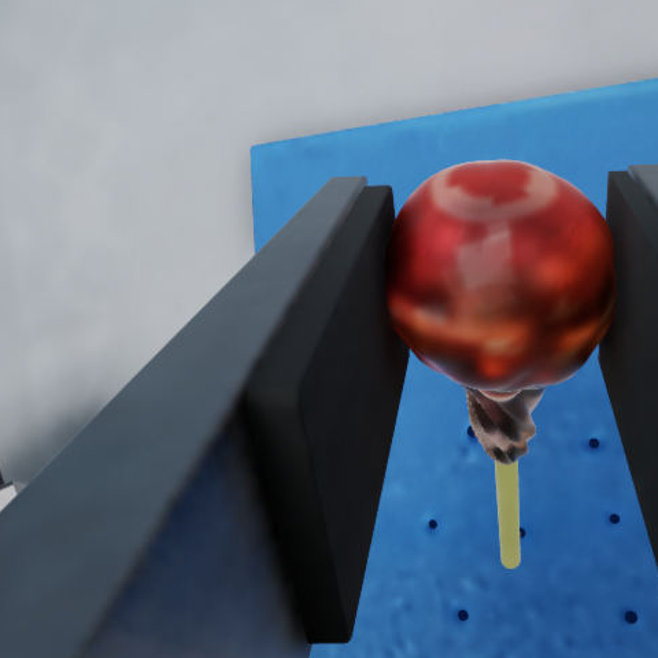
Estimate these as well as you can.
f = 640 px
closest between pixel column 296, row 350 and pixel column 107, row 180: pixel column 296, row 350
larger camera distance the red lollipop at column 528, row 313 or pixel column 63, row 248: pixel column 63, row 248
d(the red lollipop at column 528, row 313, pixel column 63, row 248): 27.8 cm
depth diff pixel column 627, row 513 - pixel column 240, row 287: 13.5 cm
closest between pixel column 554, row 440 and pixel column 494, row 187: pixel column 494, row 187
